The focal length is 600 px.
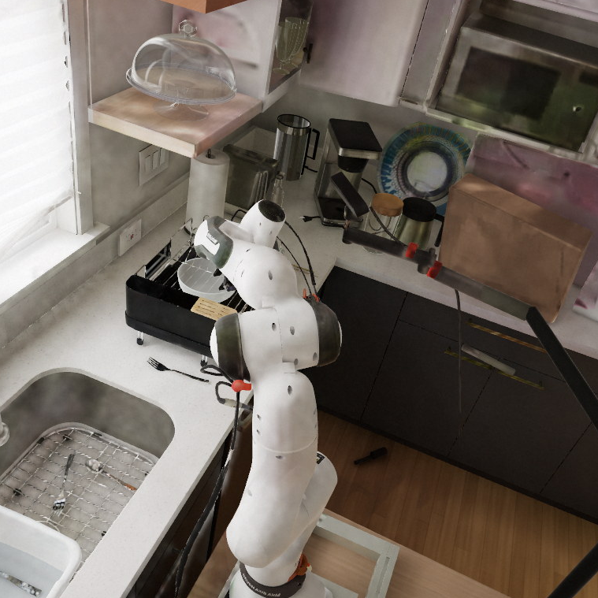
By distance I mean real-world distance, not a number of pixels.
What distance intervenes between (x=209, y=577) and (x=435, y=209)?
1497 mm

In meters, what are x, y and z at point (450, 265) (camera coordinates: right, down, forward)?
(0.553, -0.124, 2.181)

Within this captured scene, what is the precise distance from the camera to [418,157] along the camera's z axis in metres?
2.465

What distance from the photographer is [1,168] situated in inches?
53.09

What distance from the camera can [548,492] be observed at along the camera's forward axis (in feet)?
8.143

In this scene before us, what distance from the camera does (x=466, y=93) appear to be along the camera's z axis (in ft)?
6.640

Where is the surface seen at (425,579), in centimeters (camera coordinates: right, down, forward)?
(30.8, 68.5, 145.9)

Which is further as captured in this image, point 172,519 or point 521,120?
point 521,120

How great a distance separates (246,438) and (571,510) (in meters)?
1.613

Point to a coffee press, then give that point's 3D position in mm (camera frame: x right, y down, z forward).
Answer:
[287,151], at (-46, -617, 2499)

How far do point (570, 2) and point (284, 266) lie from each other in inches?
55.43

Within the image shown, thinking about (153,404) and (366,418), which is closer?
(153,404)

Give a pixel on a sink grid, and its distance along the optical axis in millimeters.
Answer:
(17, 493), 1485 millimeters

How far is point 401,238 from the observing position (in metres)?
2.264

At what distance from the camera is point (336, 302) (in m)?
2.343

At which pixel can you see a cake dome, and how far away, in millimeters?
(183,57), 1470 millimeters

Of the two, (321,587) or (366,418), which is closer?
(321,587)

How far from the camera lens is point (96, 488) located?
1.558 m

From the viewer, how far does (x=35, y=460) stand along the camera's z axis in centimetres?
158.3

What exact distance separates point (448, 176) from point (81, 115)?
148.5cm
